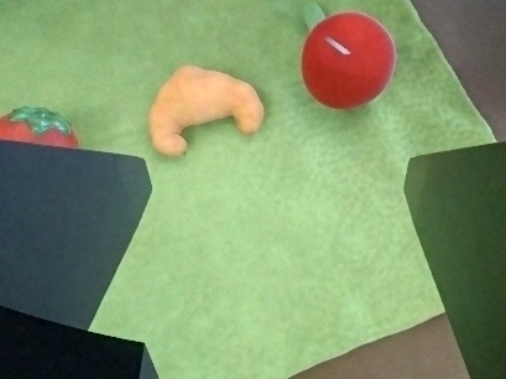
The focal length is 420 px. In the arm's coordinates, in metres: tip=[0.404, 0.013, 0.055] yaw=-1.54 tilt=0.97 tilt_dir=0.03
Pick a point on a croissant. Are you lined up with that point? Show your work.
Croissant: at (189, 104)
Where the gripper would land if lowered straight down: (285, 225)
Error right in the picture ≈ -0.050 m
Error up in the picture ≈ 0.059 m
Picture right, in the arm's axes = (cos(yaw), sin(yaw)) = (cos(-1.54), sin(-1.54)) = (0.031, -1.000)
Picture up, in the arm's axes = (-sin(yaw), cos(yaw)) = (1.000, 0.031)
Move = error right × picture right + error up × picture up = -0.050 × (0.031, -1.000) + 0.059 × (1.000, 0.031) = (0.057, 0.052) m
Goal = tip + move = (0.404, 0.013) + (0.057, 0.052) = (0.461, 0.065) m
Length of the move = √(0.057² + 0.052²) = 0.077 m
Lined up (within 0.02 m)? 0.077 ≥ 0.02, so no
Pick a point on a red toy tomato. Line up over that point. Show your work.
Red toy tomato: at (334, 56)
Where the gripper would land if lowered straight down: (285, 225)
Error right in the picture ≈ 0.023 m
Error up in the picture ≈ 0.074 m
Picture right, in the arm's axes = (cos(yaw), sin(yaw)) = (cos(-1.54), sin(-1.54)) = (0.031, -1.000)
Picture up, in the arm's axes = (-sin(yaw), cos(yaw)) = (1.000, 0.031)
Move = error right × picture right + error up × picture up = 0.023 × (0.031, -1.000) + 0.074 × (1.000, 0.031) = (0.075, -0.021) m
Goal = tip + move = (0.404, 0.013) + (0.075, -0.021) = (0.479, -0.008) m
Length of the move = √(0.075² + (-0.021)²) = 0.078 m
Lined up already (within 0.02 m)? 0.078 ≥ 0.02, so no
